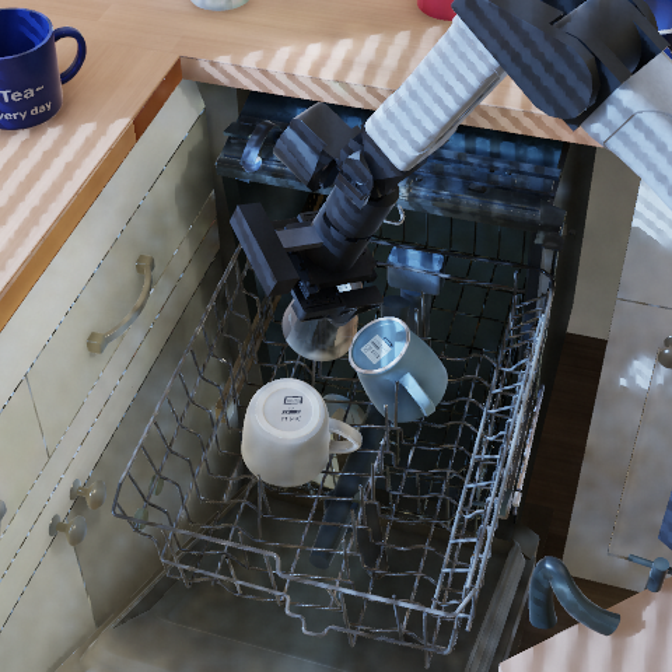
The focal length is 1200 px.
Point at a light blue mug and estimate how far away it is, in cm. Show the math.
Location: (387, 363)
Edge pixels: (365, 326), (430, 414)
Size in pixels = √((430 - 365)² + (414 - 326)²) = 109 px
Actual size ≈ 12.4 cm
Distance = focal length · actual size / size in pixels = 1200 · 12.4 / 109 = 136.5 cm
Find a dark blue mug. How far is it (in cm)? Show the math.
Location: (7, 70)
Edge pixels: (7, 8), (44, 123)
Size in pixels = √((44 - 7)² + (123 - 8)²) = 121 px
Actual size ≈ 12.5 cm
Distance = focal length · actual size / size in pixels = 1200 · 12.5 / 121 = 124.0 cm
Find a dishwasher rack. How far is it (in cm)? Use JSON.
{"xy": [403, 266], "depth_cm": 138.5}
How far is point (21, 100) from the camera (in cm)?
121.5
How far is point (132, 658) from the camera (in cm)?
126.0
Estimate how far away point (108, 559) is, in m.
1.427
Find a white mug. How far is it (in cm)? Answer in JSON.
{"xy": [275, 413], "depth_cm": 128.4}
